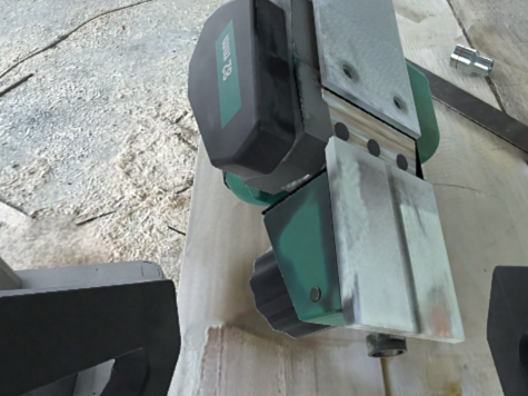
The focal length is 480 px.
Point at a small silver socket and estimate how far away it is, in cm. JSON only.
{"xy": [462, 53], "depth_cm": 45.6}
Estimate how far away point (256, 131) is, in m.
0.198
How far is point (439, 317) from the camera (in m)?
0.217
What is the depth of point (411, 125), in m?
0.272
